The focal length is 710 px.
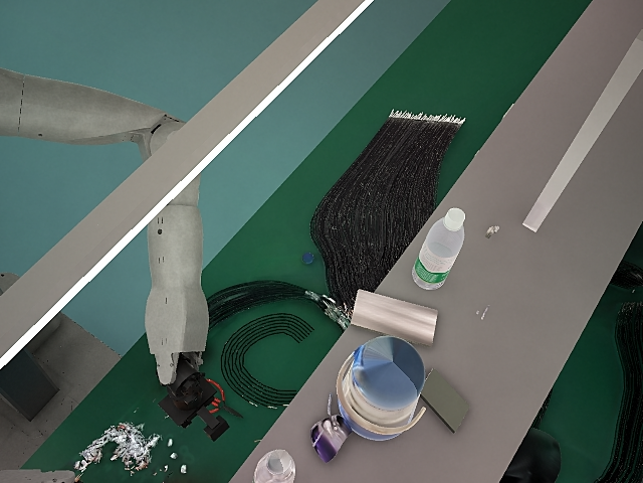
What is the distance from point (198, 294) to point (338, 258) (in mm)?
602

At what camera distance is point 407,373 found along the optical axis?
41.13 inches

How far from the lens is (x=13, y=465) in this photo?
2047 mm

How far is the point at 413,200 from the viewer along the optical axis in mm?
1988

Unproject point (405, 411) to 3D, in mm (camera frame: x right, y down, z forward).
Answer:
(129, 261, 1092)

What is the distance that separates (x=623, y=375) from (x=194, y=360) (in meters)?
1.097

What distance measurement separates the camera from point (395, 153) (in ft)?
6.742

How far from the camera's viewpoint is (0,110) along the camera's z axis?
123.0 cm

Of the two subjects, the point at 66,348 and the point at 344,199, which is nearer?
the point at 344,199

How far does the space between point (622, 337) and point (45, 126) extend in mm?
1464

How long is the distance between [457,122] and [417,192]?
0.960ft

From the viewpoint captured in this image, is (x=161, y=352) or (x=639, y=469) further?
(x=639, y=469)

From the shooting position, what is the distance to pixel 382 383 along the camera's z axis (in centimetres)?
103.8

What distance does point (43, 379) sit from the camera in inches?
80.35

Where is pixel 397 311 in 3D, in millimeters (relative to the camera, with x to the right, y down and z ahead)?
(140, 129, 1305)

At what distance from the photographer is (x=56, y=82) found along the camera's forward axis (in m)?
1.291

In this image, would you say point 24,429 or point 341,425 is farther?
point 24,429
